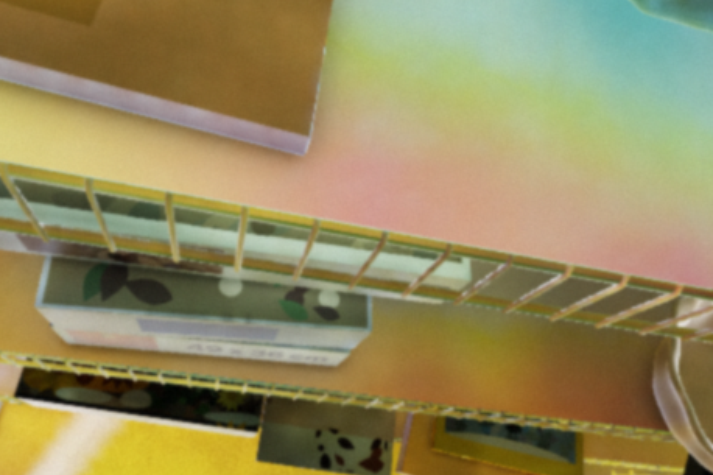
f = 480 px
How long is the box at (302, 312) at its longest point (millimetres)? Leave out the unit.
231
